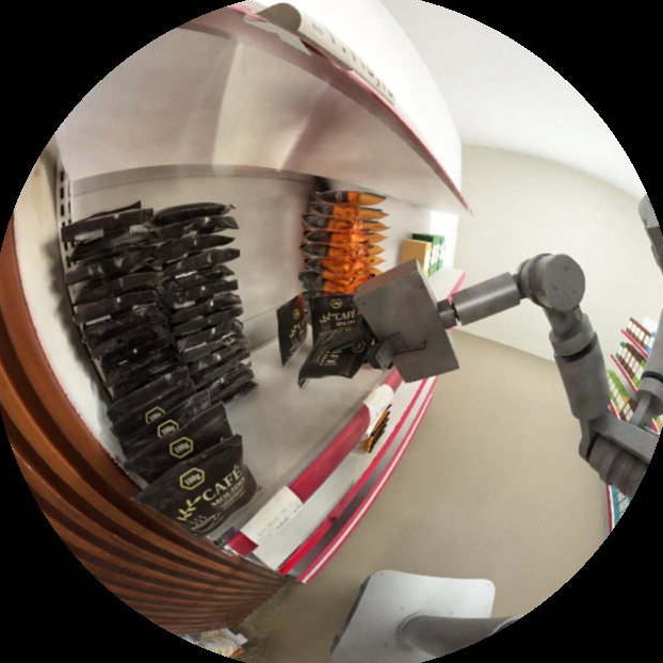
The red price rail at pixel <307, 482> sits 257 millimeters from the camera.
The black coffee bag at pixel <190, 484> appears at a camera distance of 140 millimeters.
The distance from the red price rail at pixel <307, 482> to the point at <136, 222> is 363 millimeters.
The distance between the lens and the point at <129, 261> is 181 millimeters.
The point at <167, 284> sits 228 millimeters from the camera.
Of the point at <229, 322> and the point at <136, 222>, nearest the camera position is the point at <136, 222>.
